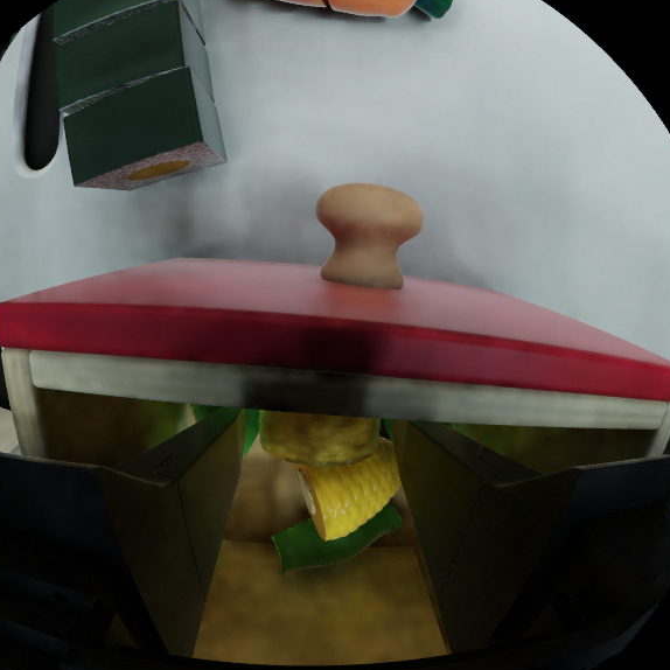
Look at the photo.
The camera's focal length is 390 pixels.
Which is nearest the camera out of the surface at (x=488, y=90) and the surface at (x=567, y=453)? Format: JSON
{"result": "surface at (x=567, y=453)"}
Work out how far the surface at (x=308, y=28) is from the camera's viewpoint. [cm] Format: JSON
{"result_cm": 10.2}
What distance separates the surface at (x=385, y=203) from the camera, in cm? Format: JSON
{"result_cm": 7.0}
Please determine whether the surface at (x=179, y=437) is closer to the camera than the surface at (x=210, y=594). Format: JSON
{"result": true}
